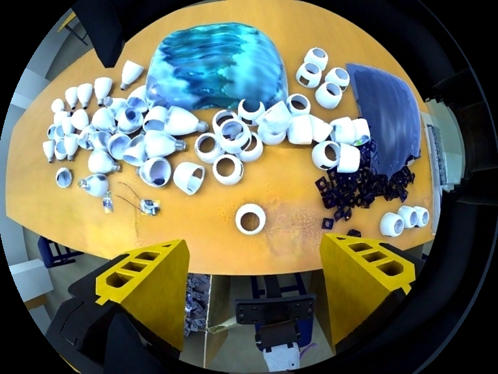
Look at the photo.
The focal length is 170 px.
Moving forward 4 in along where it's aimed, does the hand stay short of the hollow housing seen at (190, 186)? yes
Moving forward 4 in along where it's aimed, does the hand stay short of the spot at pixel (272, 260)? yes
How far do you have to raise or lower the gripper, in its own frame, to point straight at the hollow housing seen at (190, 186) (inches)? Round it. 4 in down
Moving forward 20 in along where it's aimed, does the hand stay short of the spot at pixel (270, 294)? no
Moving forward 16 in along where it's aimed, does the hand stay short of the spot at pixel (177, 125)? no
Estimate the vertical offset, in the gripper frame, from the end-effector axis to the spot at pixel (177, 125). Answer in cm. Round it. 4 cm up
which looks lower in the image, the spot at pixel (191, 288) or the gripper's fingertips the spot at pixel (191, 288)
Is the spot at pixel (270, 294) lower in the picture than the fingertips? yes
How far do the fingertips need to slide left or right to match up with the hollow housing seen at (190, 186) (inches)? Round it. 5 in to the left
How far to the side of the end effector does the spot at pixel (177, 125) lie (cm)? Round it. 16 cm to the left
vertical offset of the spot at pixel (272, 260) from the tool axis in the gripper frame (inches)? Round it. 10 in down
